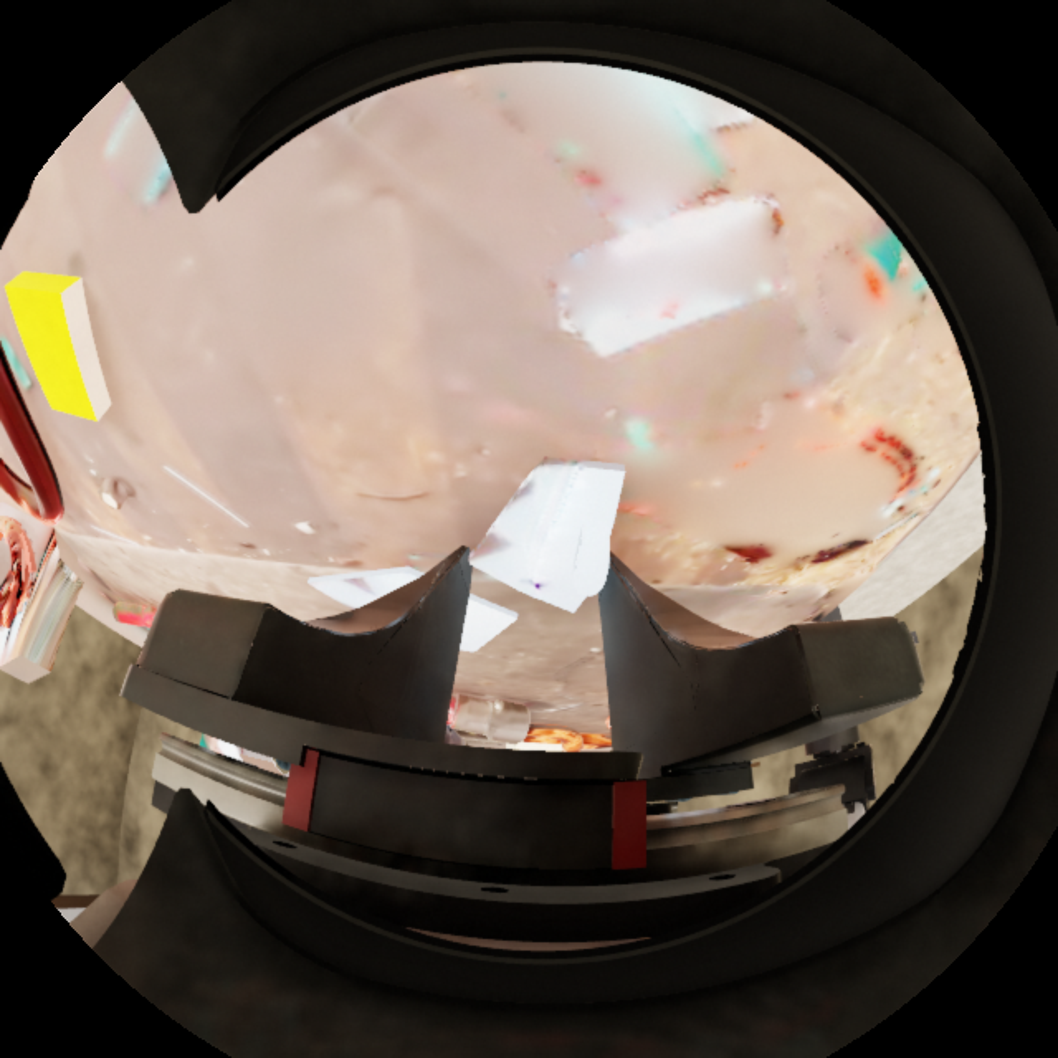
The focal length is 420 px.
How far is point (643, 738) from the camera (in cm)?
8.5
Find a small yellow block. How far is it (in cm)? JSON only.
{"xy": [78, 395], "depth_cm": 7.4}
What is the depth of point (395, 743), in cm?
3.0
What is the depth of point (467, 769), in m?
0.029
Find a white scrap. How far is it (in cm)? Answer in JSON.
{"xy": [572, 554], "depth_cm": 14.1}
